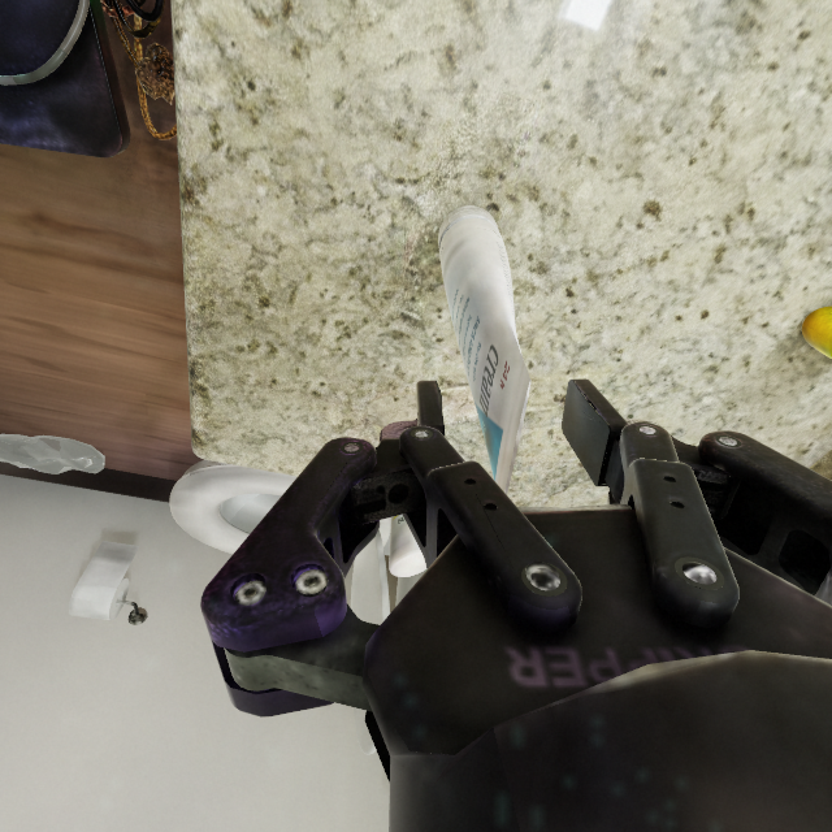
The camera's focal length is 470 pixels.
How far away is pixel [290, 128] from the hand's fingertips?
A) 0.20 m
B) 0.09 m
Answer:
A
Is the tool tip left of pixel [226, 342]?
A) Yes
B) No
Answer:
B
Which way is pixel [259, 117] from the gripper, left or right?
A) left
B) right
Answer:
A
would 0.24 m of forward travel leave the gripper short of pixel [259, 117]
A) No
B) Yes
Answer:
A
How far above or below the gripper's pointing line does pixel [259, 117] sit in the in-hand camera?
A) up 0.10 m
B) down 0.10 m
Answer:
A
Camera-to-pixel [226, 342] range?
A) 0.35 m
B) 0.08 m
C) 0.74 m
D) 0.16 m
Answer:
A
